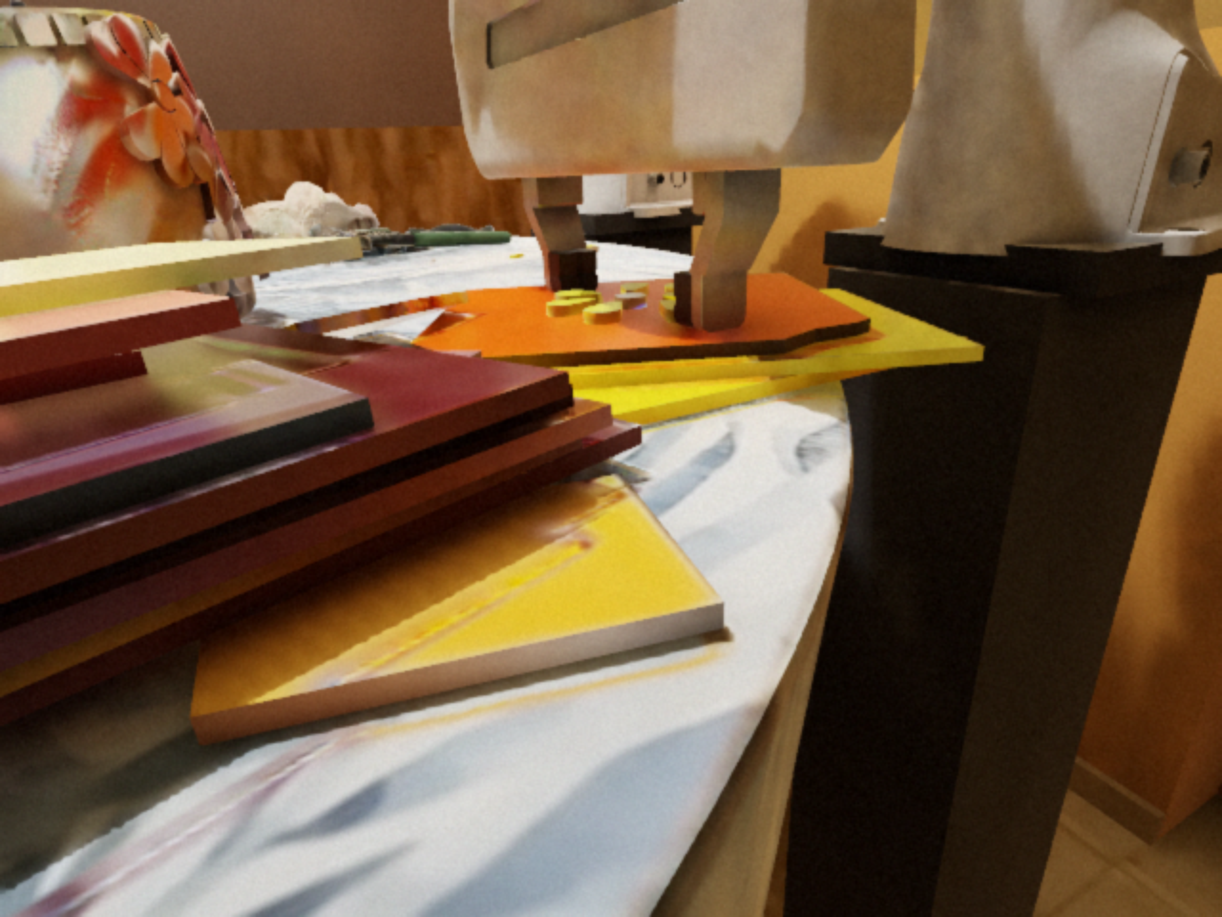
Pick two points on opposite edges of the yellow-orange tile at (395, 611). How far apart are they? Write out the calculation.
Physical size ≈ 7.0 cm
Opposite edges: (198, 656), (679, 547)
Size in the image = √((679 - 198)² + (656 - 547)²) = 493 px
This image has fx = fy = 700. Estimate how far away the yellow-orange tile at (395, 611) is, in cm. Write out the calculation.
Depth = focal length · physical size / size in the image = 700 · 7.0 / 493 = 9.9 cm
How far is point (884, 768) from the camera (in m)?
0.492
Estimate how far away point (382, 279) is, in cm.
46.9
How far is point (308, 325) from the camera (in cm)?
19.7
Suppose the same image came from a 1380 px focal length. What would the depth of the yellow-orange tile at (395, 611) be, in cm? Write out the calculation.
Depth = focal length · physical size / size in the image = 1380 · 7.0 / 493 = 19.6 cm
